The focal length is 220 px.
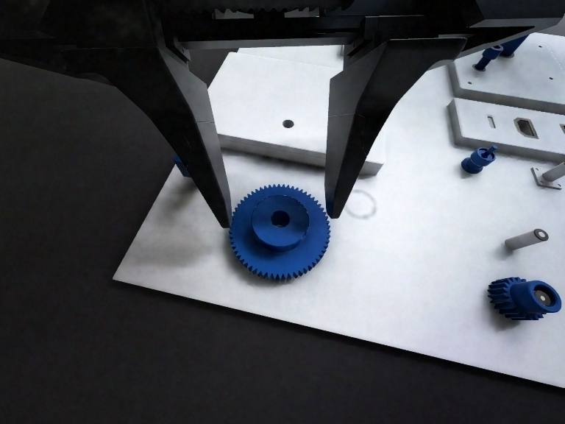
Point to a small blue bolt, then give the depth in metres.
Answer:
(487,54), 0.206 metres

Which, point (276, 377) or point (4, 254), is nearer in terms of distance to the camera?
point (276, 377)

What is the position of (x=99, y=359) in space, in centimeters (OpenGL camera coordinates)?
(-9.7, -7.8, -11.5)

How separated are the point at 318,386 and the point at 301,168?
136 millimetres

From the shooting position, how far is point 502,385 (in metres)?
0.115

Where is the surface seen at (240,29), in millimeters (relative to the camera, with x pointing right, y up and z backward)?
(-16, 68, -81)

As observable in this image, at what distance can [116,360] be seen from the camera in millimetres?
115

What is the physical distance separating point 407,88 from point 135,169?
7.27 inches

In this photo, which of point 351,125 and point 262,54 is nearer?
point 351,125

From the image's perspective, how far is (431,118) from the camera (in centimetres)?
19.7

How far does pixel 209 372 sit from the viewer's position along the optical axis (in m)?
0.114

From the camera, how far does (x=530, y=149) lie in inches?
6.81

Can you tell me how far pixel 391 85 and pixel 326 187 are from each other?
0.054 meters

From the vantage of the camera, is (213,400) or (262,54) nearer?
(213,400)

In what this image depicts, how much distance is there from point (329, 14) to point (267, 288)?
13.0cm

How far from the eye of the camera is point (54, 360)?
0.375ft

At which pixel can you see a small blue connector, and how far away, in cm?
[483, 153], 16.0 cm

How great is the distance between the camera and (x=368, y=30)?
3.18 inches

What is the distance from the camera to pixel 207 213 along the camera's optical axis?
0.148 meters

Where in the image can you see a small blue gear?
(511, 291)
